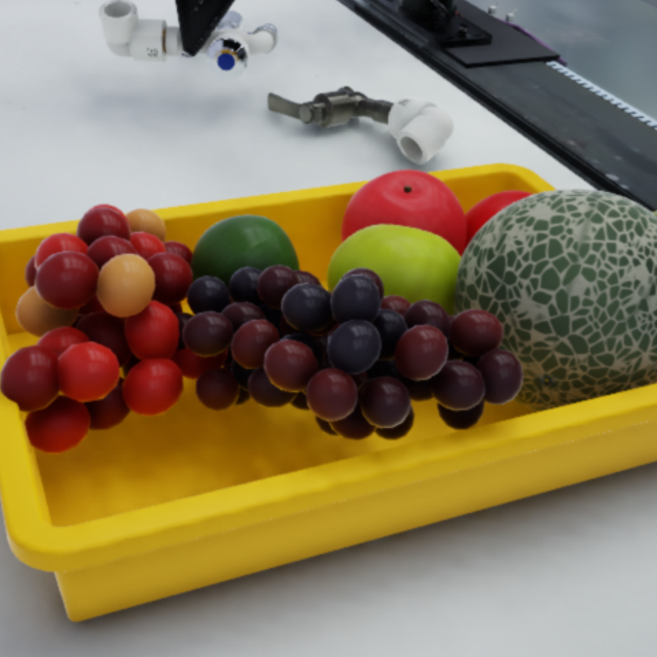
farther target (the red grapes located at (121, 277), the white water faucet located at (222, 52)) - the white water faucet
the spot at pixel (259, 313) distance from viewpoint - 0.45 meters
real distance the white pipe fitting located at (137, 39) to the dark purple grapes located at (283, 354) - 0.53 meters
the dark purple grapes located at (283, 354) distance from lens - 0.39 meters
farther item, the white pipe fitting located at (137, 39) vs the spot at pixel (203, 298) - the white pipe fitting located at (137, 39)
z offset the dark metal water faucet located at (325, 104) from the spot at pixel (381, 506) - 0.38 meters
